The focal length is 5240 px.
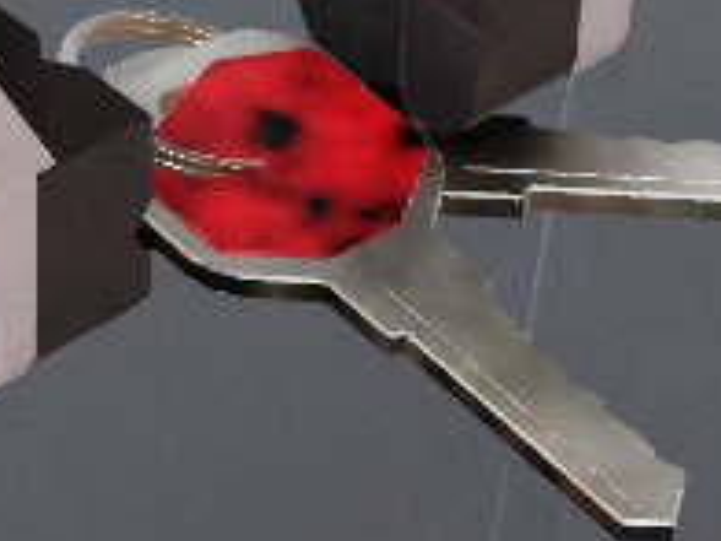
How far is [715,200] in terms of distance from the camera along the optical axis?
0.345 meters

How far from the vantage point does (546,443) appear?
32.4cm

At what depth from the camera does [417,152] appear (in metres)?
0.342

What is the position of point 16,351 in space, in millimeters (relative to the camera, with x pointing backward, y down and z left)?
(-323, 5, 21)

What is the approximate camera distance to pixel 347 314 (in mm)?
333

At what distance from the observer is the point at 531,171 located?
1.134ft

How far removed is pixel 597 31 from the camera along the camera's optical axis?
35.0 centimetres

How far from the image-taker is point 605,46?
13.84 inches

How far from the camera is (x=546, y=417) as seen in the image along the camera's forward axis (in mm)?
325

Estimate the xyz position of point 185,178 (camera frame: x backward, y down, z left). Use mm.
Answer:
(-339, -6, 11)

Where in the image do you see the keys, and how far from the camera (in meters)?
[266, 156], 0.341 meters
